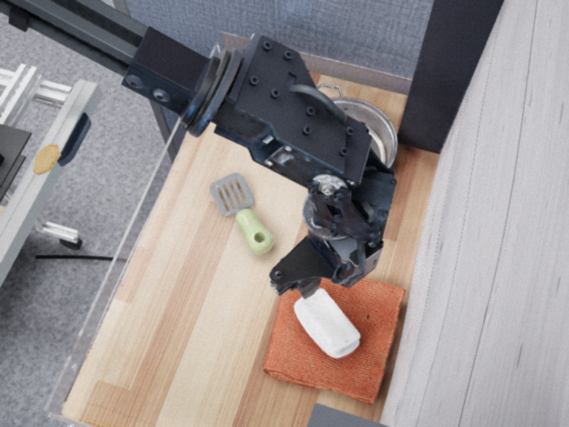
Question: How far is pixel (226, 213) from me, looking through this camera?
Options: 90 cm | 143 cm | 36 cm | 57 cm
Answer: 57 cm

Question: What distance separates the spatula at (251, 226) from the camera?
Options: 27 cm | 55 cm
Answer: 55 cm

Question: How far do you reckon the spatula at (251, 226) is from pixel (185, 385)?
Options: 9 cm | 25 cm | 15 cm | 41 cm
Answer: 15 cm

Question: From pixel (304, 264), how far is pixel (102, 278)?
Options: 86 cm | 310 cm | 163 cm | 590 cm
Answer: 86 cm

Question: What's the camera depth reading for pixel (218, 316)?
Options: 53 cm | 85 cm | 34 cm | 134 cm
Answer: 53 cm

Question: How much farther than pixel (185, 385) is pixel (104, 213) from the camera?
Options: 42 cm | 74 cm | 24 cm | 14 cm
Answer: 74 cm

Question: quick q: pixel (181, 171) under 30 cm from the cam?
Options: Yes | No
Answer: No

